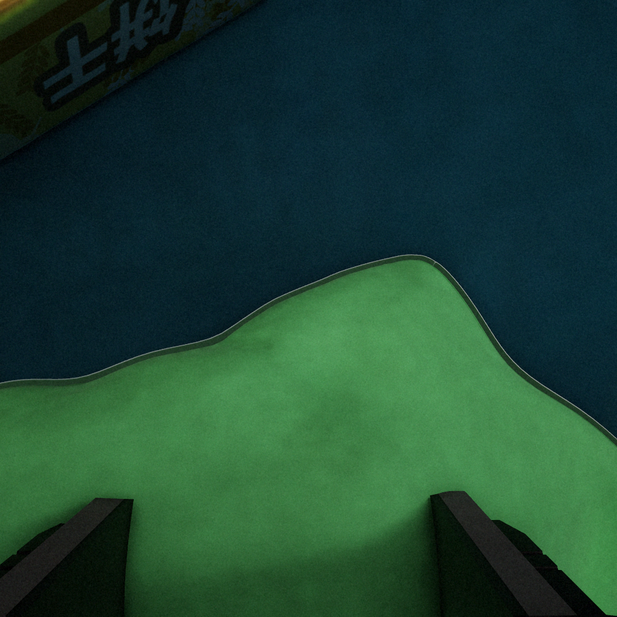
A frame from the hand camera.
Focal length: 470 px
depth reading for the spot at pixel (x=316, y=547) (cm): 7
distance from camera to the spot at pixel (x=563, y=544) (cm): 10
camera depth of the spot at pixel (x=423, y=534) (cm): 8
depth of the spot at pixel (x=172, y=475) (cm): 8
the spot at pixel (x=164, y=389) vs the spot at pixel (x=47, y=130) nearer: spot at pixel (x=164, y=389)
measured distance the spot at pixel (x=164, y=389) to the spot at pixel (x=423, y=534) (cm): 5
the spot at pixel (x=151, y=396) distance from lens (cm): 9
